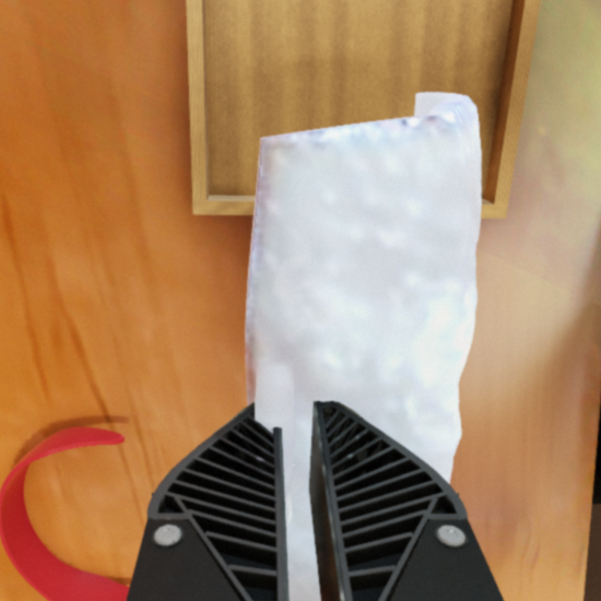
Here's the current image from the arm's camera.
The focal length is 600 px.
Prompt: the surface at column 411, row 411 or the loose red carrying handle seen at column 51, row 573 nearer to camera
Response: the surface at column 411, row 411

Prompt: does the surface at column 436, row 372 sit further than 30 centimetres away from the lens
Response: no

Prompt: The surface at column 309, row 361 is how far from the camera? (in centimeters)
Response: 13.6 centimetres

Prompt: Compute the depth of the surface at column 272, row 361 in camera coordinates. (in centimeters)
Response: 13.6 centimetres

